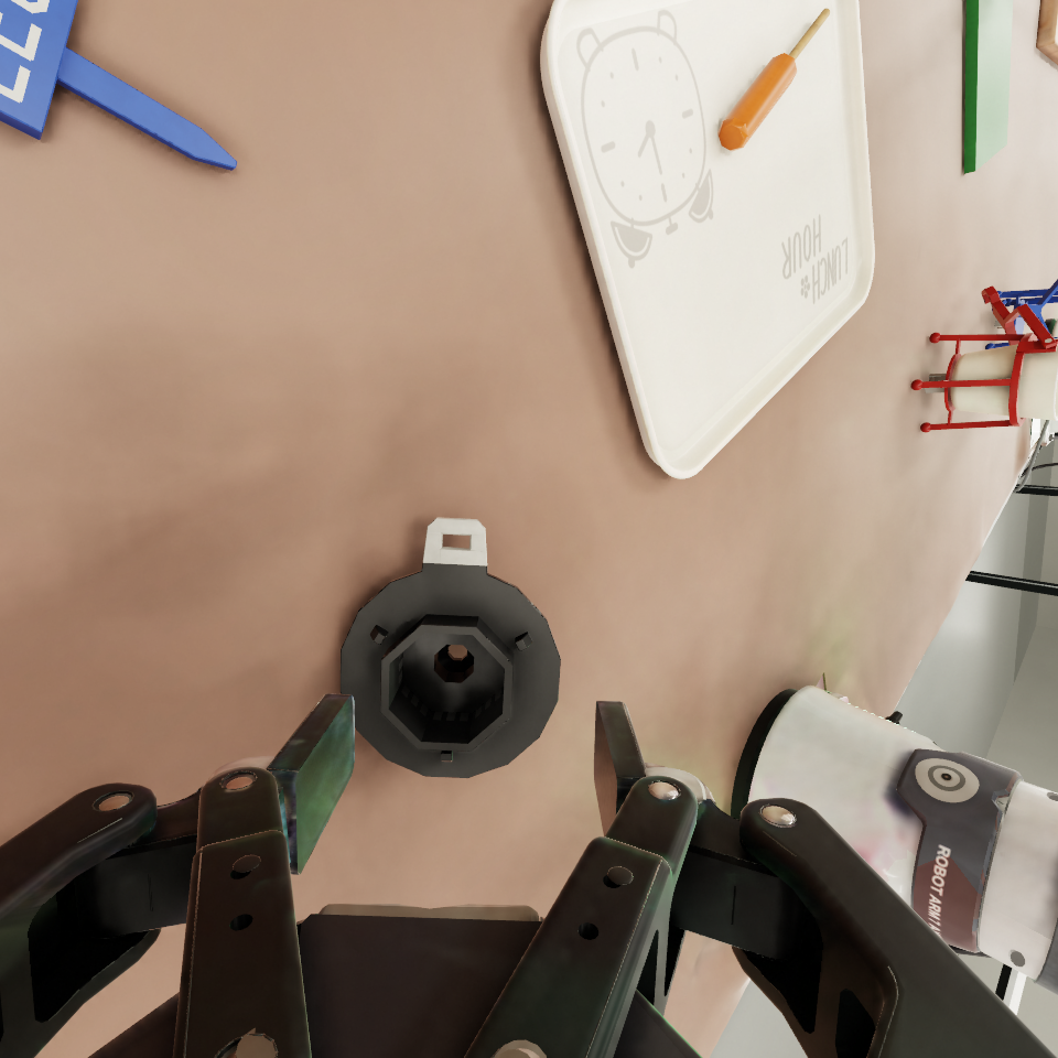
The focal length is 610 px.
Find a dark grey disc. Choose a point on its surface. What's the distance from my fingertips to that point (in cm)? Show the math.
Where the fingertips would meet: pixel (479, 729), depth ~ 15.8 cm
Dark grey disc: pixel (403, 703), depth ~ 21.9 cm
Forward = object depth - fingertip depth = 21.9 - 15.8 = 6.1 cm
Right of the fingertips ~ -3.3 cm
Down from the fingertips ~ 1.1 cm
Total distance = sqrt(forward**2 + right**2 + down**2) = sqrt(6.1**2 + (-3.3)**2 + 1.1**2) = 7.0 cm
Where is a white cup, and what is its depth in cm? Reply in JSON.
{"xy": [1053, 377], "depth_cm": 54.0}
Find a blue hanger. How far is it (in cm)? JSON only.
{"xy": [1040, 302], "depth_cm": 71.8}
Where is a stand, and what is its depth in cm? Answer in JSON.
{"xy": [983, 93], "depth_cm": 60.3}
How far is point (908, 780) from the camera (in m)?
0.401
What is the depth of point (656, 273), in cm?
30.4
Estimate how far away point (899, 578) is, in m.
0.681
